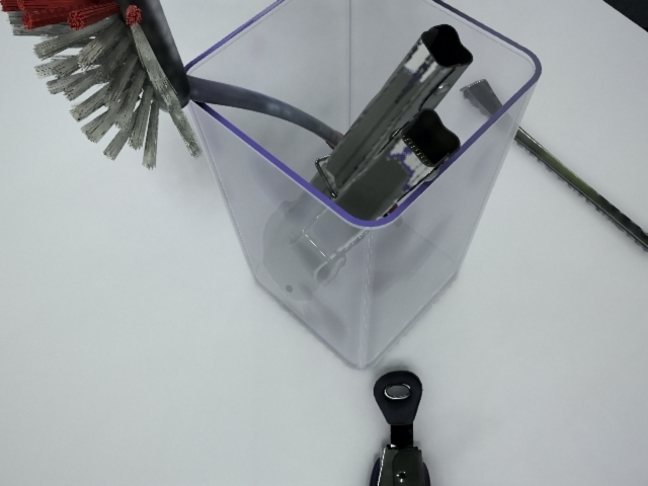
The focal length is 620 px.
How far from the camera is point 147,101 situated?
0.665 feet

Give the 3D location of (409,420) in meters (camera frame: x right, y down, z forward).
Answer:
(0.042, 0.088, 0.308)

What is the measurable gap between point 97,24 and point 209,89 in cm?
4.9

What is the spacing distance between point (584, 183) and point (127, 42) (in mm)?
310

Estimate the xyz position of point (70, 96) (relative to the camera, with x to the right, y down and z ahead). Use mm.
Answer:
(-75, -43, 185)

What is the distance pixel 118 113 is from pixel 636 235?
12.50 inches

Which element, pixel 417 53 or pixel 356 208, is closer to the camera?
pixel 417 53

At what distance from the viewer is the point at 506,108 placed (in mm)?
225

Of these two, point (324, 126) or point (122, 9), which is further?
point (324, 126)

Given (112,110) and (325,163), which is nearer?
(112,110)

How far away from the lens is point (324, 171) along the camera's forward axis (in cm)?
27.3

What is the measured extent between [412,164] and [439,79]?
0.037m

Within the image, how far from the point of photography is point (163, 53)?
0.646 ft

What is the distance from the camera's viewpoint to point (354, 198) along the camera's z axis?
225 mm

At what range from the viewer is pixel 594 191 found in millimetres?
396

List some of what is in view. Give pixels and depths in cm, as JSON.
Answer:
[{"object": "silver metal ladle", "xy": [566, 174], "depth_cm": 40.3}, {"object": "brush", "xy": [137, 26], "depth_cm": 18.3}]

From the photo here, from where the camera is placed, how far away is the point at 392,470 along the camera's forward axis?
30.3cm

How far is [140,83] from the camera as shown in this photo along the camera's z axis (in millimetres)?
198
